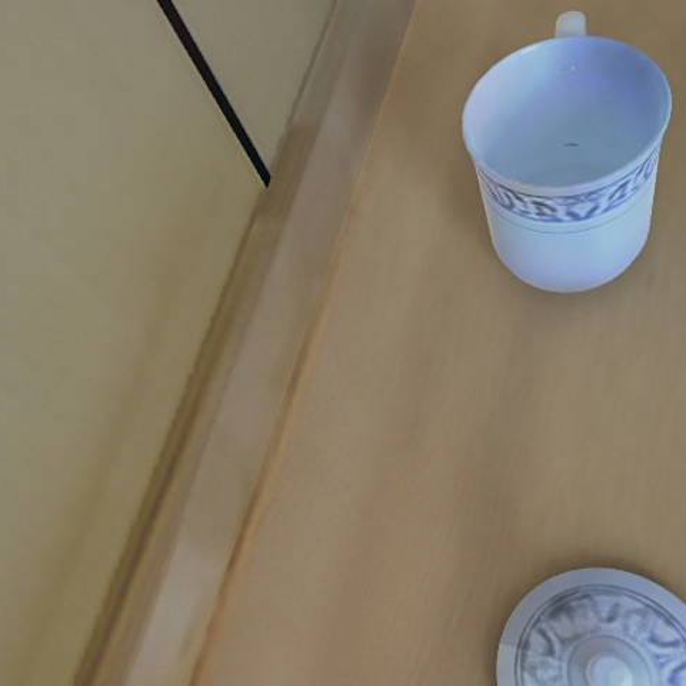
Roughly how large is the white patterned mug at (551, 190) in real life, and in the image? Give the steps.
Physical size ≈ 12.4 cm
Edges: (534, 285), (584, 17)
Apparent size = sqrt((584 - 534)^2 + (285 - 17)^2) = 273 px
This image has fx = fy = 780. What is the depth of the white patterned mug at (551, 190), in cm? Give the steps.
Distance = focal length * physical size / apparent size = 780 * 12.4 / 273 = 35.4 cm
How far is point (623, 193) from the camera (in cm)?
32.2
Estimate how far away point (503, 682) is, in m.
0.323
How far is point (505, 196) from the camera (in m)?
0.334
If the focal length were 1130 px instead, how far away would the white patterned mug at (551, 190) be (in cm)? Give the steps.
Distance = focal length * physical size / apparent size = 1130 * 12.4 / 273 = 51.3 cm
